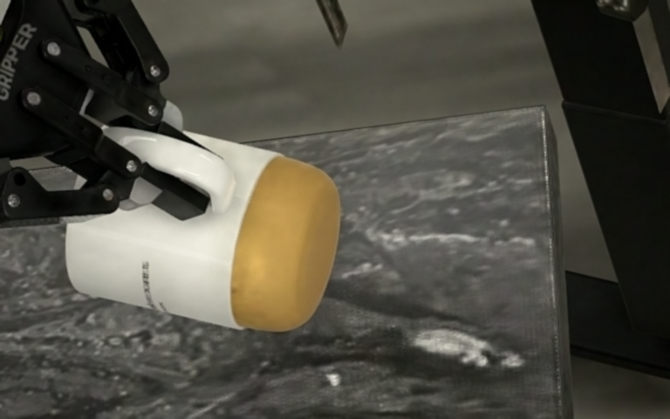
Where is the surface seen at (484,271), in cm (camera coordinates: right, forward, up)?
(7.5, 118.8, -3.1)

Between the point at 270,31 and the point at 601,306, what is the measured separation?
0.541m

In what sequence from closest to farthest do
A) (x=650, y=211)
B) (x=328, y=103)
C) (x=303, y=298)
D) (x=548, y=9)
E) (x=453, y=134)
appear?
(x=303, y=298), (x=453, y=134), (x=548, y=9), (x=650, y=211), (x=328, y=103)

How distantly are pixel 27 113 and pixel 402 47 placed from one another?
4.596 feet

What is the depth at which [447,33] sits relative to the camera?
2.414 meters

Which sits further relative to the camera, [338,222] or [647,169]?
[647,169]

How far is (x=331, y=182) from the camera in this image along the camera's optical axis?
1.133m

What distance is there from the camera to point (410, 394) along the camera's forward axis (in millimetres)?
1167

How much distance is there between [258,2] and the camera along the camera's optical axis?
8.152ft

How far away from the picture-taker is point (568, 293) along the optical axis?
2.119m

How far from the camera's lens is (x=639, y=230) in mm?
1861

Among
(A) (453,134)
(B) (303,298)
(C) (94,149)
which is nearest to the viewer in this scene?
(C) (94,149)

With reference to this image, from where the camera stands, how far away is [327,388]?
3.867ft

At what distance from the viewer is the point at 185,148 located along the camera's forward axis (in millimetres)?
1074

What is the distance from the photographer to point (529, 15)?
240.1cm

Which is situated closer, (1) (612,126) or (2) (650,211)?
(1) (612,126)

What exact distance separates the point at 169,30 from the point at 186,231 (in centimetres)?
140.7

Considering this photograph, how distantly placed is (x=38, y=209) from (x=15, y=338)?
214mm

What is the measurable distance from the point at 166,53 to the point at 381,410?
135.6 cm

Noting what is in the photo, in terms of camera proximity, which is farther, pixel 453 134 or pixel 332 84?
pixel 332 84

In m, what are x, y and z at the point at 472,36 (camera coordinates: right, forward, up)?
(0.139, 2.406, 0.175)

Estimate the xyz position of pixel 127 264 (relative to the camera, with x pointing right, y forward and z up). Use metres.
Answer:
(-0.097, 1.118, -0.026)
